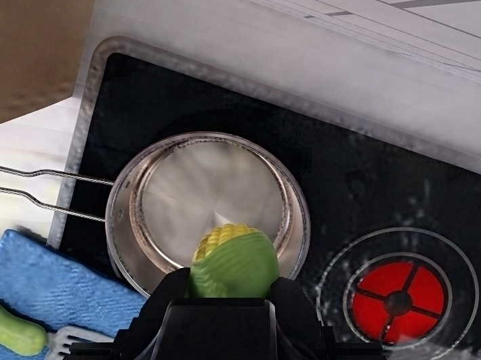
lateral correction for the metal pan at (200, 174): left by 2.1 cm
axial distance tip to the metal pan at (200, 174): 7.2 cm
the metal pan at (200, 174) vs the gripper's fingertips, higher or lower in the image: higher
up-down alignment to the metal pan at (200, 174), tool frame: up by 2.7 cm
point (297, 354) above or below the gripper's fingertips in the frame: below
